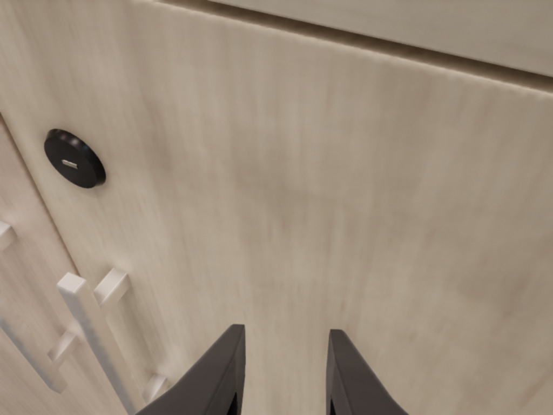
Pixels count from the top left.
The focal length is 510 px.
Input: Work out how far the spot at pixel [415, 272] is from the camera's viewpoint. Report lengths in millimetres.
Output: 125 mm
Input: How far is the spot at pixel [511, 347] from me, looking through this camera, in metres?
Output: 0.128 m
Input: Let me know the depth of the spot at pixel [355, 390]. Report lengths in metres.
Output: 0.081 m
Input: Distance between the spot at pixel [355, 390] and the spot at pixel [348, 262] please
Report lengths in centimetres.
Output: 5.5 cm
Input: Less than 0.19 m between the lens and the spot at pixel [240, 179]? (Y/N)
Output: Y
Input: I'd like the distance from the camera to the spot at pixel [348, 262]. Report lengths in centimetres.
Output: 13.4 cm
